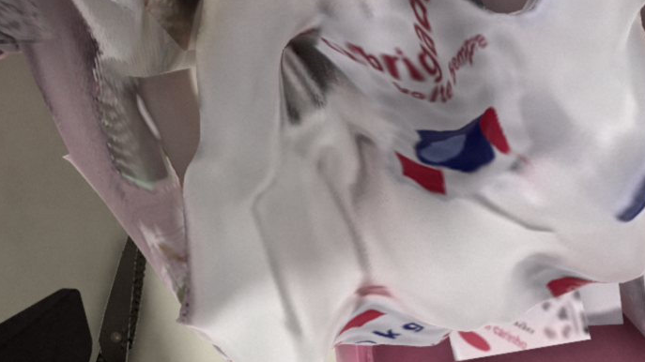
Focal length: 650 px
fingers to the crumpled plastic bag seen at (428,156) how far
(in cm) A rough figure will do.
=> 6 centimeters
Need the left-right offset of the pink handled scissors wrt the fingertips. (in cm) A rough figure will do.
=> 10 centimeters left
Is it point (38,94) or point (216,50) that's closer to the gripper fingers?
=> point (216,50)
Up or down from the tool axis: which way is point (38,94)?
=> down
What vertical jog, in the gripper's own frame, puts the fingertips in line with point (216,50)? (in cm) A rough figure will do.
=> 3 centimeters up
